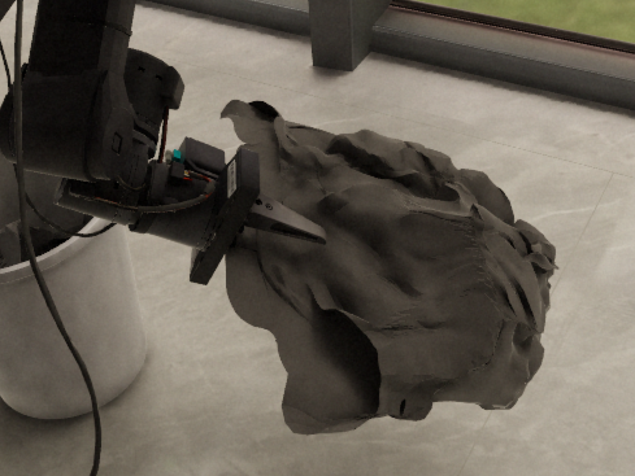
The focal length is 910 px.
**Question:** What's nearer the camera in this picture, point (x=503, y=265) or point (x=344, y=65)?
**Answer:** Point (x=503, y=265).

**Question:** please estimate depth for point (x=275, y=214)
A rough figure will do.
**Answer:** 0.7 metres.

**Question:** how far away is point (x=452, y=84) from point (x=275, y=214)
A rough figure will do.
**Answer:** 0.8 metres.

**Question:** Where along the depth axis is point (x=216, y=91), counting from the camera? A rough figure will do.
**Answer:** 1.4 metres.

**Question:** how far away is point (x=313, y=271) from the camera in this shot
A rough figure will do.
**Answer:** 0.7 metres.

